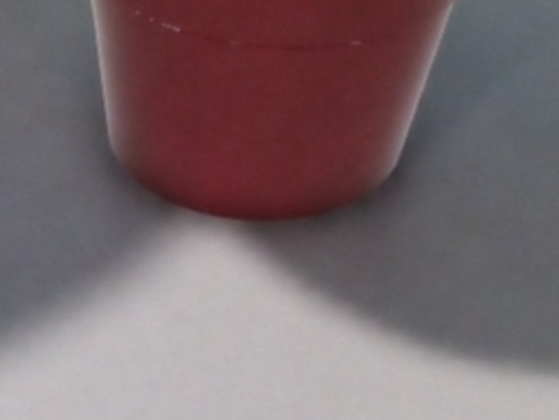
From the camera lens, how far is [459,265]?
0.239m

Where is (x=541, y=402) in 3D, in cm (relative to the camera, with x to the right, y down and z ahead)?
(4.2, 3.1, 21.3)

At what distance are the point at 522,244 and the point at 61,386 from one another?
0.088 meters

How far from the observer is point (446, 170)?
0.857 feet

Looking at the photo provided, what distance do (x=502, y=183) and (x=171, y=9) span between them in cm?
7.8

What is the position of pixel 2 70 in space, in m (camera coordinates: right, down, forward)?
(-0.057, -0.029, 0.280)

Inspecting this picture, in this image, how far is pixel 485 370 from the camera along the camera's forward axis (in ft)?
0.717

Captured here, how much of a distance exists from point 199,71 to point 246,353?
47 millimetres

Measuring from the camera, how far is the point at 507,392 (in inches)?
8.45

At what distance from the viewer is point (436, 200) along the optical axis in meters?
0.253

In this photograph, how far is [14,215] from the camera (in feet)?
0.797

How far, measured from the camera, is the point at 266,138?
0.758 feet

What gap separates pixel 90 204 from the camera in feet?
0.810

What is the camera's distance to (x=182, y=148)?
0.777 feet

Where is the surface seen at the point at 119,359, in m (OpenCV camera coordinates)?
(-0.026, 0.024, 0.216)
